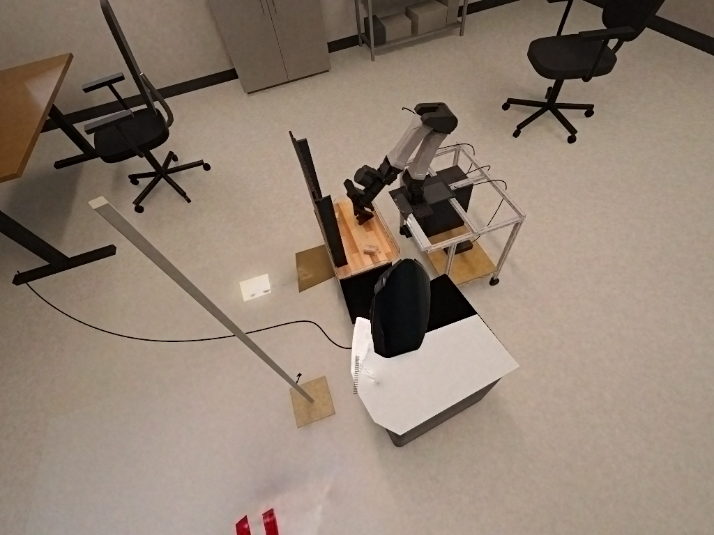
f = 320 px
1. what is distance of the spot at pixel 41,127 to the camera
1.8 m
2. what is distance of the spot at pixel 584,38 to the camera
1.8 m
3. what is distance of the spot at pixel 458,385 to the camera
1.0 m
4. what is distance of the spot at pixel 362,237 to the camera
1.3 m
5. what is distance of the spot at pixel 417,267 to the camera
1.1 m
6. what is distance of the spot at pixel 628,30 to the camera
1.7 m
7. Give me the range from the camera to the spot at pixel 139,143.
2.1 m
